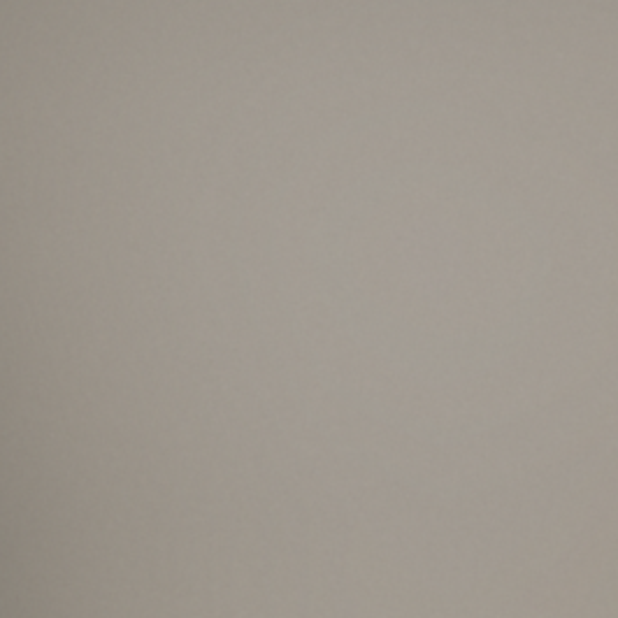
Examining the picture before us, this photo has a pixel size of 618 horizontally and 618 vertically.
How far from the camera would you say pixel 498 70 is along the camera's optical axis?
0.21 meters

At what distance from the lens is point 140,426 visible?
229 millimetres

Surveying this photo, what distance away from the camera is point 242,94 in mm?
210

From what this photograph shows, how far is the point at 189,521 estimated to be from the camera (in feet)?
0.77

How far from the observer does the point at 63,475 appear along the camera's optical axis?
23.2 cm

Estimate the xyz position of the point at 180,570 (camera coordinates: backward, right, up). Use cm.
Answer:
(-23.9, -2.2, -4.4)

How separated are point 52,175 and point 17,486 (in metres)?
0.05

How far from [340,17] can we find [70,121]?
43 mm

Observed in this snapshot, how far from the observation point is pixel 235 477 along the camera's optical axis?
0.23 m

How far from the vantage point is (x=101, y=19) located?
20.6 centimetres

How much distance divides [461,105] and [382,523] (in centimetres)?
7.3

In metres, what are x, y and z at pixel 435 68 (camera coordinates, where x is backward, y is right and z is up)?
(-0.209, 0.019, 0.036)

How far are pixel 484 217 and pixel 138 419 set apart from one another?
65 mm

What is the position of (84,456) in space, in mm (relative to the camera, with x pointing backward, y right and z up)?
(-231, -36, -24)

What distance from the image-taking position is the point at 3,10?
0.673 ft

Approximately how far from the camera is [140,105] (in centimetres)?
21.0
